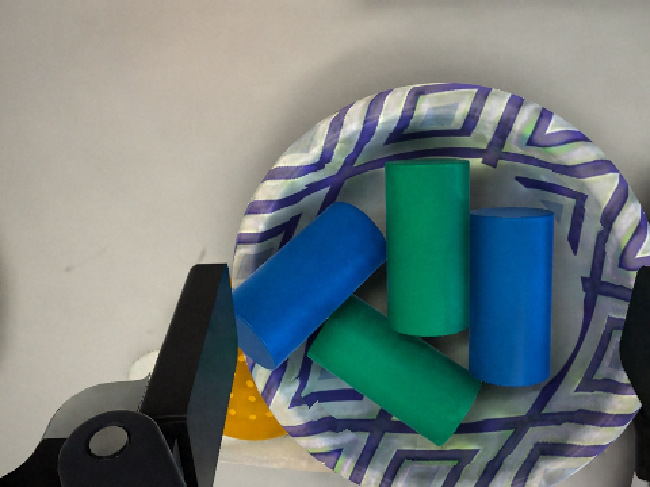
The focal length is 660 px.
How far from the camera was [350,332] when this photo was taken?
0.779ft

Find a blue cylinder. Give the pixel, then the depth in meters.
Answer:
[503, 294], 0.222 meters

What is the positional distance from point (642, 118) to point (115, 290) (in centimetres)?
22.3

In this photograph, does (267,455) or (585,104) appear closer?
(585,104)

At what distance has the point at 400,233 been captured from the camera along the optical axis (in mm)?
224

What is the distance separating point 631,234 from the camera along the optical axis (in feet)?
0.672

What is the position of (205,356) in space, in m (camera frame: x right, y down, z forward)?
(-0.018, 0.017, 0.098)

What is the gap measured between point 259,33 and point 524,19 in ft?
0.324

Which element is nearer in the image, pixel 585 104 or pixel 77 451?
pixel 77 451

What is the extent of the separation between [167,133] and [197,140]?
13mm

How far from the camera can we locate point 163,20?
0.259m

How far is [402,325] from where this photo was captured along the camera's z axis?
0.230 metres

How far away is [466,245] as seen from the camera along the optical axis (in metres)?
0.227

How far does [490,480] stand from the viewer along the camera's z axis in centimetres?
23.1

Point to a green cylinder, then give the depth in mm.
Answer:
(397, 368), 234 mm

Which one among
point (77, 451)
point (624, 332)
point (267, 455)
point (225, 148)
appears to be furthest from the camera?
point (267, 455)

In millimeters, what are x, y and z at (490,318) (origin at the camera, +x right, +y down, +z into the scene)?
(57, 26, 226)

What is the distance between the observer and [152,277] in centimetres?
28.7
